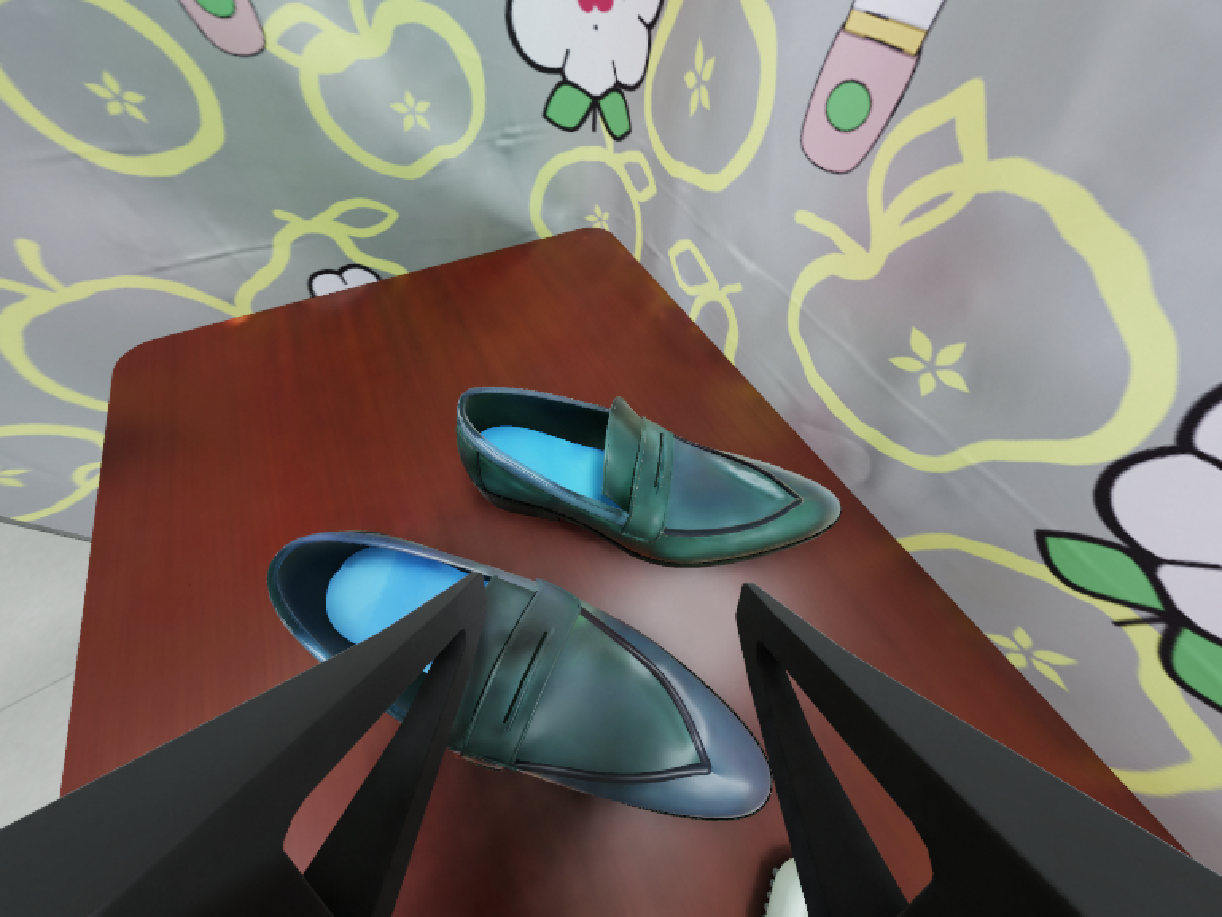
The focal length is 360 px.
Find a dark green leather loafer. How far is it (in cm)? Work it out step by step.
Location: (770, 505)
Edge pixels: (456, 415), (806, 542)
Span in the image = √((806 - 456)² + (542 - 415)²) = 372 px
Physical span ≈ 27.3 cm
Depth = focal length · physical span / span in the image = 360 · 27.3 / 372 = 26.4 cm
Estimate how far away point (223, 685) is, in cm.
24.7
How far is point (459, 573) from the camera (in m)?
0.259
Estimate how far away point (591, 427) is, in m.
0.304
